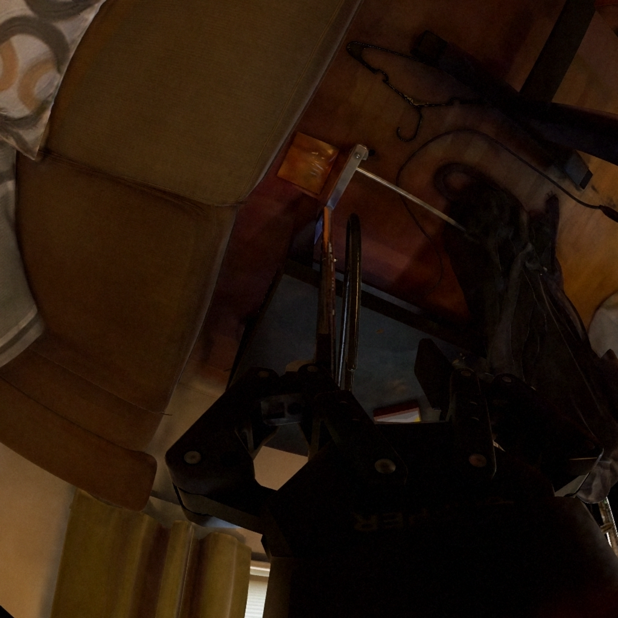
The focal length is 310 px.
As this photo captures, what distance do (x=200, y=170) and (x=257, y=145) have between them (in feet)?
0.275

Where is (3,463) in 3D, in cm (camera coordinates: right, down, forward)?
(-110.4, 55.7, 63.6)

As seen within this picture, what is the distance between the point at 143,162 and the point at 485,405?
18.02 inches

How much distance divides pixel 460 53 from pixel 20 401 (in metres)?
1.424

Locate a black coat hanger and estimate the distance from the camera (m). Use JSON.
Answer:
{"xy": [354, 220], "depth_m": 0.197}

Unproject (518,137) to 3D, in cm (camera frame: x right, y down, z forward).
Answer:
(60.4, -49.6, 66.5)

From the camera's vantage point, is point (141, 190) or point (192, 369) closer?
point (141, 190)

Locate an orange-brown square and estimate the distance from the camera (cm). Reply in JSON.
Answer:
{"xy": [310, 160], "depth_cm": 74.3}

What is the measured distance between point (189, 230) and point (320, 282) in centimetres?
21.2

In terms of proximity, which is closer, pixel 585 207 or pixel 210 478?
pixel 210 478

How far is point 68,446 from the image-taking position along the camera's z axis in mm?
592

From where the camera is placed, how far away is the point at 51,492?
2.247 ft

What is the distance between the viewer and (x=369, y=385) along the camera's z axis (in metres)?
0.632

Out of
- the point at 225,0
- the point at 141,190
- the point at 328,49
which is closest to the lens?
the point at 225,0

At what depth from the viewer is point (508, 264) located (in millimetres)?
637

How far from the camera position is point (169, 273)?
468 mm

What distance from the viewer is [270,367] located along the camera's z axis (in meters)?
0.612

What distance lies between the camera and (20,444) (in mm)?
522

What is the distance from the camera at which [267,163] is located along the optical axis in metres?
0.408

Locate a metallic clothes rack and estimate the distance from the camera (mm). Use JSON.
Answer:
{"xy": [328, 287], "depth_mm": 450}
